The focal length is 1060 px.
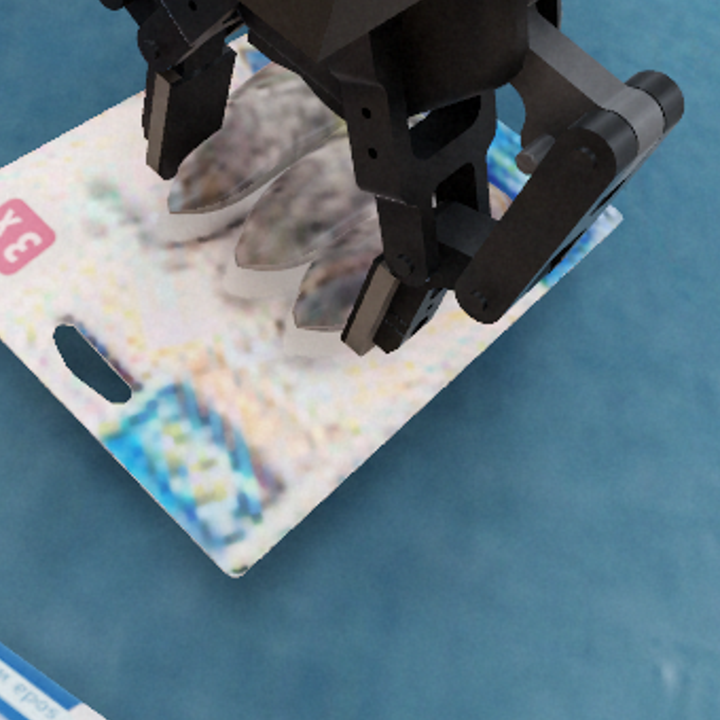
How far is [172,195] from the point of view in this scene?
277 millimetres

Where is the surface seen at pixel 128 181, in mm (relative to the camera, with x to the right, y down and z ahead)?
(-65, -50, 288)

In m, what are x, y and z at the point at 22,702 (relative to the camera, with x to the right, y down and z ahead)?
(-0.064, 0.064, 0.201)

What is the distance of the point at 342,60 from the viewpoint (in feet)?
0.648

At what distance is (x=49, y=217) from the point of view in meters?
0.275

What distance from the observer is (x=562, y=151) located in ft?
0.611

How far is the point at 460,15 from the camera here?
7.25 inches

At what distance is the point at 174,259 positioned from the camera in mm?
278

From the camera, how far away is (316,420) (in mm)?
263

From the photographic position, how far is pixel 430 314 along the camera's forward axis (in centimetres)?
26.3

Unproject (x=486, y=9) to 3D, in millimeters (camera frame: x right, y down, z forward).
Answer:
(22, -61, 180)

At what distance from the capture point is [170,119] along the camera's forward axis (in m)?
0.262
